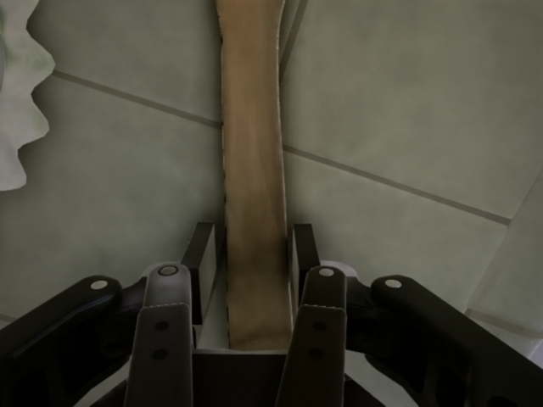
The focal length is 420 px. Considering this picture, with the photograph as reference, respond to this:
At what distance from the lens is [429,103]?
152mm

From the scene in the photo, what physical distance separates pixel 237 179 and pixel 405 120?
6.6 cm

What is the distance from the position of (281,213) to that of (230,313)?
0.160ft

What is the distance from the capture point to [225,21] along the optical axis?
0.133 m

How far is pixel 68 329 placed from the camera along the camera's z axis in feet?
0.341

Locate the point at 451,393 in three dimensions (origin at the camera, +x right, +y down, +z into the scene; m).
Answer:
(0.045, 0.047, 0.104)

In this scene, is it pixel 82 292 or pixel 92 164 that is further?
pixel 92 164

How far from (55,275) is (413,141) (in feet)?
0.514

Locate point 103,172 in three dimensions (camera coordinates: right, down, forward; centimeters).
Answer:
(-6.5, -1.2, 16.2)

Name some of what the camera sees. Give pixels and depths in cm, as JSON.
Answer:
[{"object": "wooden utensil", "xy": [262, 225], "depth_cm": 15.7}]

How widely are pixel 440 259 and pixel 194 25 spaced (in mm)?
133

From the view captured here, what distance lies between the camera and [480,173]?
162mm

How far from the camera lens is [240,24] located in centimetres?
13.4

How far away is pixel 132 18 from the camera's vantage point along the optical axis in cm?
14.2

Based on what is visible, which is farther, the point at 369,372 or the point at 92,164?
the point at 369,372

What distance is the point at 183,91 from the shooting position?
151 millimetres

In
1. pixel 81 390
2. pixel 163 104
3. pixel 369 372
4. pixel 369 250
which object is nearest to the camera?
pixel 81 390

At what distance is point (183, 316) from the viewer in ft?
0.318
